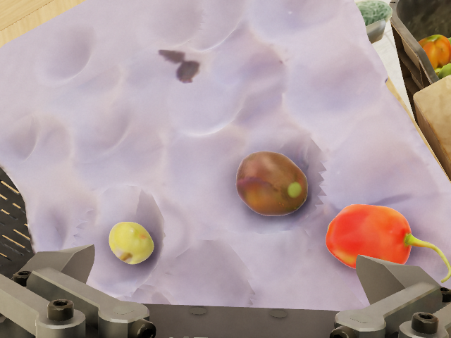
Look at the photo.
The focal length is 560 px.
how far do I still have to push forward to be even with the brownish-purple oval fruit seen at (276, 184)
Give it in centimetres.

approximately 10.6 cm

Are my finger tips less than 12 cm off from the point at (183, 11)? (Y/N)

N

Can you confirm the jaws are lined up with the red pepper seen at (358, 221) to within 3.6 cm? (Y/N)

N

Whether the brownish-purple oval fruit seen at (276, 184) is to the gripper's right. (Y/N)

Y

